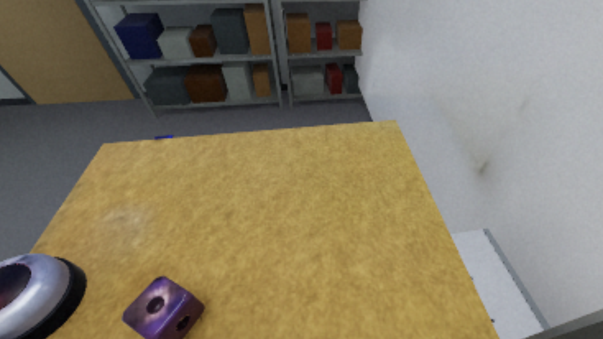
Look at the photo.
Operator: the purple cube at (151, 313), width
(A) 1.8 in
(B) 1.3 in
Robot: (A)
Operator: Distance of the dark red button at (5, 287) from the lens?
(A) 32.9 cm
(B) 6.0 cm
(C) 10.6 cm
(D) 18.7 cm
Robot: (D)
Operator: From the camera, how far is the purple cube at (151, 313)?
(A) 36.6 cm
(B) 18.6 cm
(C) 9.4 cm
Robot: (B)
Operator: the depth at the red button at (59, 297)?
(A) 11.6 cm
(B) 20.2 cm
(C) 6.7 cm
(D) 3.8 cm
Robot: (B)
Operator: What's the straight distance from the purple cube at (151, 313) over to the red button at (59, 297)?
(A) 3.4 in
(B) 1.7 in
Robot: (A)
